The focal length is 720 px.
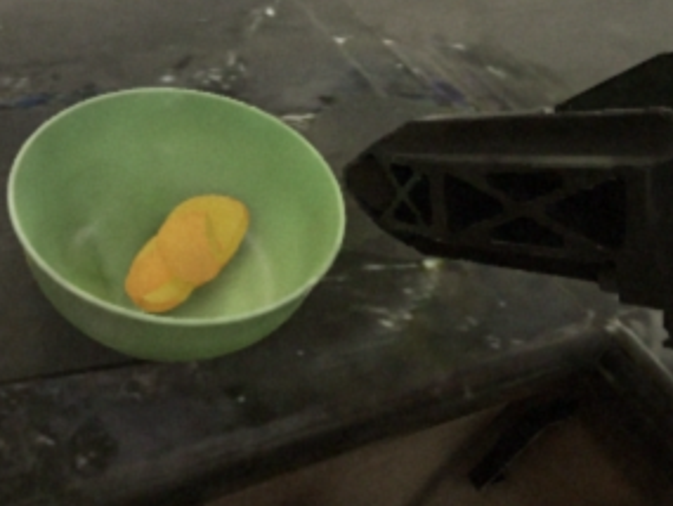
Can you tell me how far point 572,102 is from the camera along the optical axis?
23.3 cm

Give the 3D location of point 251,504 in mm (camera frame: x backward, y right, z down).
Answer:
(-461, -59, 163)

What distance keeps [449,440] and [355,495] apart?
3.17 inches

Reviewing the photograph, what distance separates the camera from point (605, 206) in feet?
0.431

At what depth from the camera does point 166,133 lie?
1.209 feet

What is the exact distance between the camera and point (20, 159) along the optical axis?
29.6 cm

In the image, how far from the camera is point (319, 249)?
332 mm

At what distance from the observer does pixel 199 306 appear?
354 millimetres

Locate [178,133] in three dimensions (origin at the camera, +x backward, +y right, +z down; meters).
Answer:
(-0.370, -0.086, -0.063)

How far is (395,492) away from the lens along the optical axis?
0.605 m

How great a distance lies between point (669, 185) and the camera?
12.1 cm
